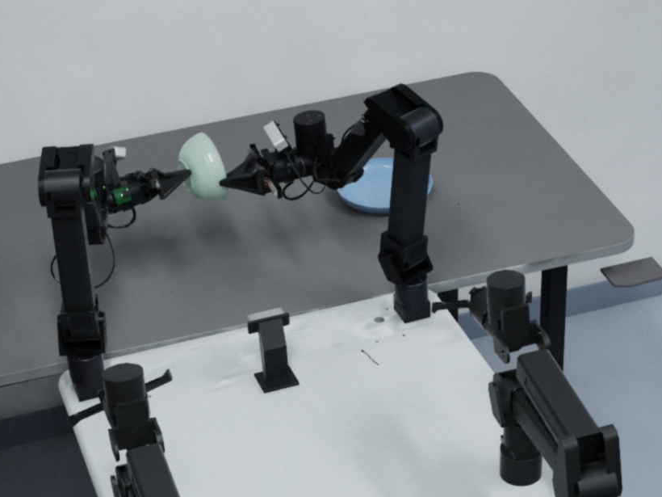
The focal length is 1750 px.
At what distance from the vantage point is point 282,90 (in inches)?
153.01

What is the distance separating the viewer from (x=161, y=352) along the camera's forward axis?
3.16 m

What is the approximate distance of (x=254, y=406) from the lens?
3008 millimetres

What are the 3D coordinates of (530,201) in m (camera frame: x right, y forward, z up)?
(0.404, 3.539, 0.095)

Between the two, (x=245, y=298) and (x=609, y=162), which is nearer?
(x=245, y=298)

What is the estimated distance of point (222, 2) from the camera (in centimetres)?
372.6

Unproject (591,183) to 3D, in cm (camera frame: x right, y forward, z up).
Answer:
(53.3, 358.7, 13.2)

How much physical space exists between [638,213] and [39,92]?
1576mm

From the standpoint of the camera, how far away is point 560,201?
139.16 inches

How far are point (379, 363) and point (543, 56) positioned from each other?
1235 millimetres

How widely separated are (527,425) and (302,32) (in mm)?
1424

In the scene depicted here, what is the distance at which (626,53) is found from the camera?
4135 mm

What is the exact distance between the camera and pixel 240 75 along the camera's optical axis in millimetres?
3832

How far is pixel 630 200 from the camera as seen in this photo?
436.4 cm

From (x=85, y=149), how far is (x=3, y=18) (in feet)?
2.53

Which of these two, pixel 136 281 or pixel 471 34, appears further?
pixel 471 34

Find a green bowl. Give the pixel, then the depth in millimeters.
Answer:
(201,158), 3215 millimeters

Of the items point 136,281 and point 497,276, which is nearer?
point 497,276
